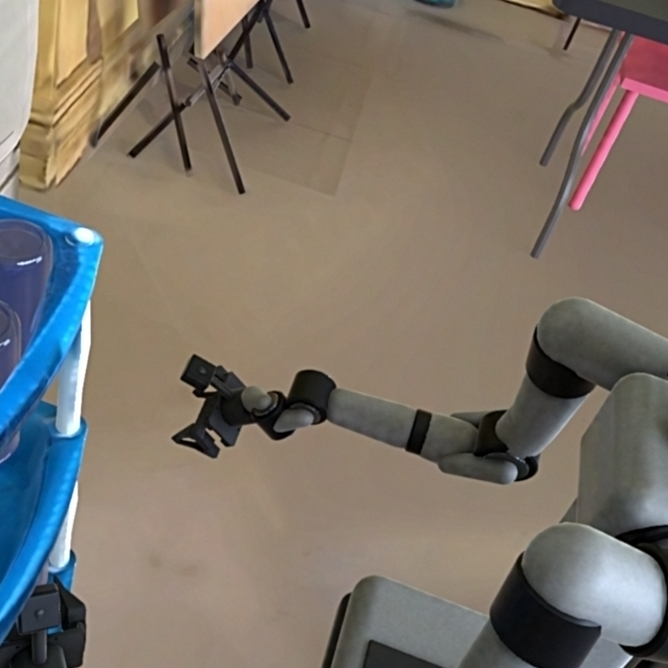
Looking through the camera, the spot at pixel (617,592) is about 30.3 inches away.
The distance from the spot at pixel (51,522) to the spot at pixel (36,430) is 5.0 inches.
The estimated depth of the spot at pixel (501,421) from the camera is 49.8 inches.
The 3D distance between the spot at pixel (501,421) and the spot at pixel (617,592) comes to 19.8 inches.
